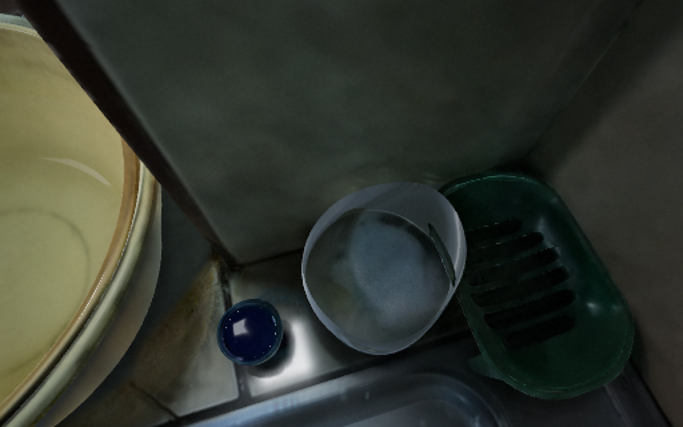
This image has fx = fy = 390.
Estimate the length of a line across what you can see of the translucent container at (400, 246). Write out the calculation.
True span ≈ 10.3 cm
Opposite edges: (323, 324), (447, 200)
Span in pixels = √((447 - 323)² + (324 - 200)²) = 175 px
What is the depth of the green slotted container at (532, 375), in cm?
26.0
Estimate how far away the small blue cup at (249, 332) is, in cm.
24.4
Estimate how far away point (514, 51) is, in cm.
19.0
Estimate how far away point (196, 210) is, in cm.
22.5
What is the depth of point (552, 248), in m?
0.308
